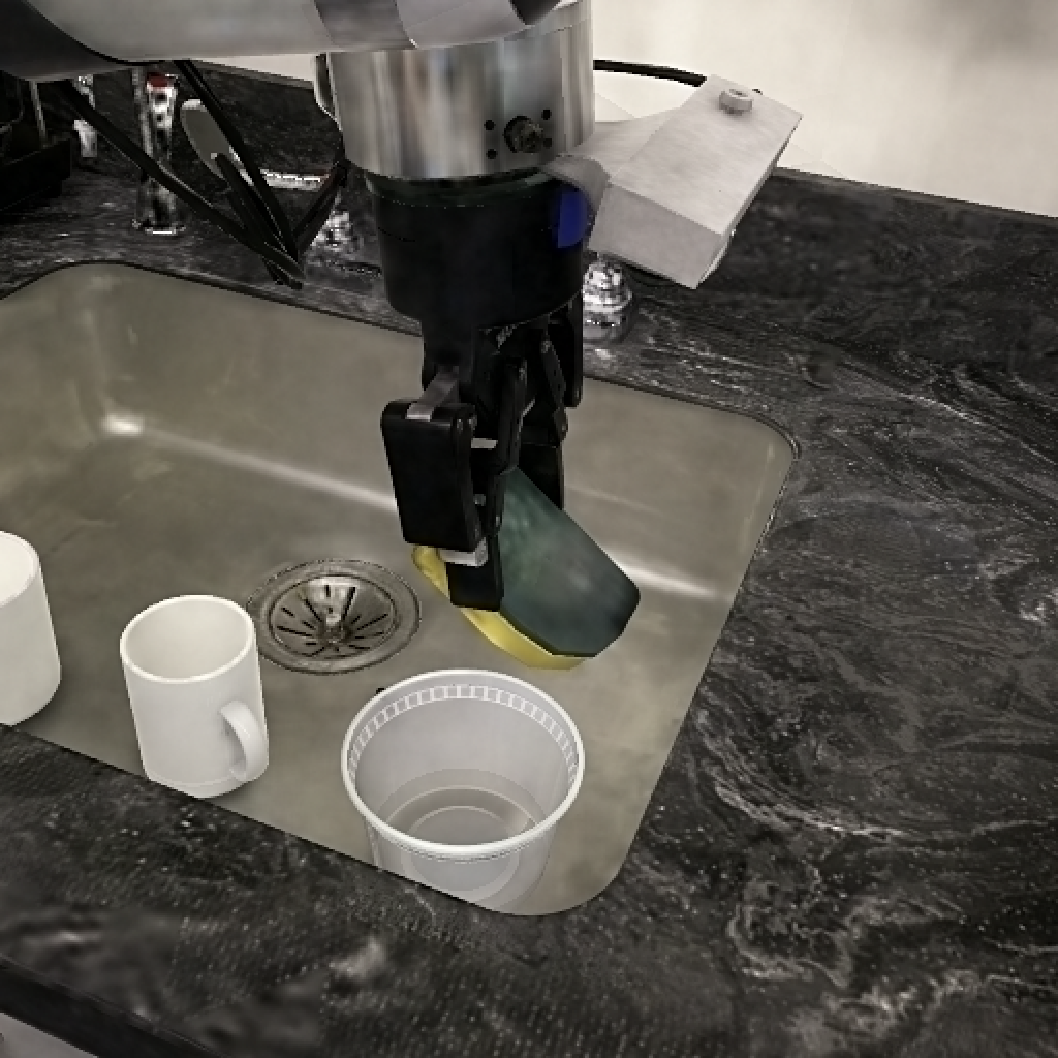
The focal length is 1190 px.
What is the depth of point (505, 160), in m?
0.377
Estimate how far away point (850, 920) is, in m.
0.431
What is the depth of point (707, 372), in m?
0.756
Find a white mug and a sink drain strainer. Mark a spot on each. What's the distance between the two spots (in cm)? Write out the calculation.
White mug: pixel (168, 664), depth ≈ 65.5 cm
Sink drain strainer: pixel (321, 606), depth ≈ 80.6 cm
Offset in the image plane ≈ 6.2 cm
Depth offset = 80.6 - 65.5 = 15.1 cm
Straight-line distance = √(offset in the image plane² + depth offset²) = √(6.2² + 15.1²) = 16.3 cm
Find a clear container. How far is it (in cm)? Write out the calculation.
Location: (453, 734)
Edge pixels: (345, 733), (562, 816)
Size in pixels = √((562 - 345)² + (816 - 733)²) = 232 px
Physical size ≈ 11.5 cm
Distance = focal length · physical size / size in pixels = 1190 · 11.5 / 232 = 59.0 cm
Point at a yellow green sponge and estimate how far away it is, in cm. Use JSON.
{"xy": [563, 598], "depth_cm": 50.2}
